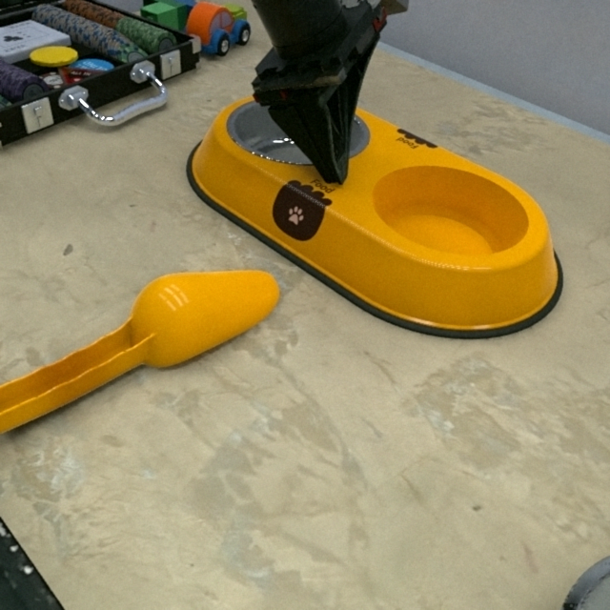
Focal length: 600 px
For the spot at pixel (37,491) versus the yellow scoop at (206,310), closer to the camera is the spot at pixel (37,491).
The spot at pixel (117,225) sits 50.8 centimetres from the camera.
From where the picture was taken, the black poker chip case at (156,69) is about 69.8 centimetres away.
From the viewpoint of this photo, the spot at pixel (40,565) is 30.0 centimetres away.
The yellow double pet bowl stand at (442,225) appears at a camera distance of 54.3 centimetres.
